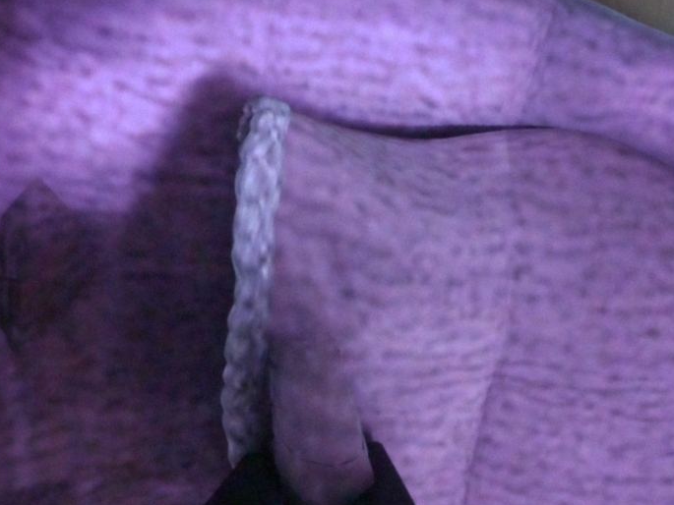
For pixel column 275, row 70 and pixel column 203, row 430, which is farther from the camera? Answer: pixel column 203, row 430
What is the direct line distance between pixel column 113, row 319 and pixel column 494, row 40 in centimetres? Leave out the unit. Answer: 7.1
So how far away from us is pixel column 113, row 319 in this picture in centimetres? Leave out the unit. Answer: 11.4
